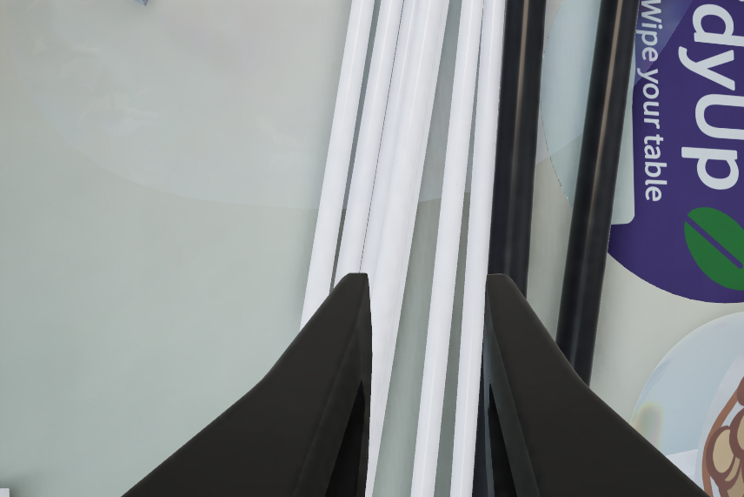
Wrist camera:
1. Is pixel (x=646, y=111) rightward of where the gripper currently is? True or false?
true
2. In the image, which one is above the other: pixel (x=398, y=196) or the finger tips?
In the image, pixel (x=398, y=196) is above the finger tips.
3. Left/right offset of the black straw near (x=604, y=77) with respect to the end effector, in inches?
1.9 inches to the right, more or less.
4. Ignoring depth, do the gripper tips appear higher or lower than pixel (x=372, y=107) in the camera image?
The gripper tips are lower in the camera image.
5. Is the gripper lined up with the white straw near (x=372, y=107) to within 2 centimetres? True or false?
false
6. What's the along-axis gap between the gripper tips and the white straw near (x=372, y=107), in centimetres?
12.0 centimetres from the fingertips.
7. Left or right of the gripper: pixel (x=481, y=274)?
Right, no doubt.
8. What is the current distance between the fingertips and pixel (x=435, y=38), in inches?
The fingertips are 5.4 inches from pixel (x=435, y=38).
